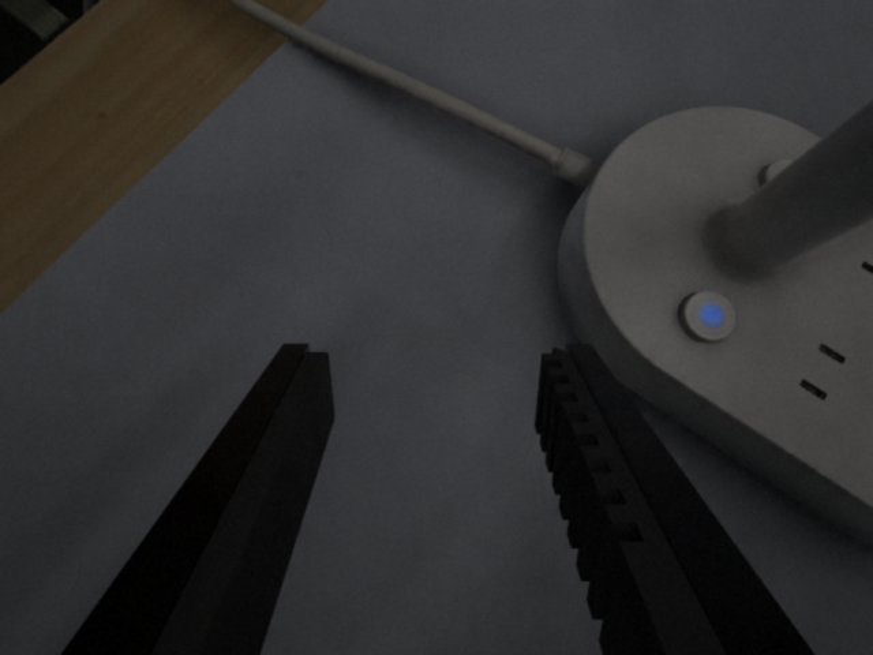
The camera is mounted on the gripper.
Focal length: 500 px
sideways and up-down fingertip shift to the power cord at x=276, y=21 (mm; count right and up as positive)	(-64, +66)
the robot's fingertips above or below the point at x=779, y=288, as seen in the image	below
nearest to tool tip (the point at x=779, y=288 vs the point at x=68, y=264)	point at x=779, y=288
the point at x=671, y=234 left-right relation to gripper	right
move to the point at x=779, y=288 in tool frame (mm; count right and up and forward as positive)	(+103, -14, +79)
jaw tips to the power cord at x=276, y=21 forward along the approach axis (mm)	170
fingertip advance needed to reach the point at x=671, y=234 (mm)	89
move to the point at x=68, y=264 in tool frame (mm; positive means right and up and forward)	(-130, -16, +108)
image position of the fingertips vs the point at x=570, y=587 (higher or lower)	higher
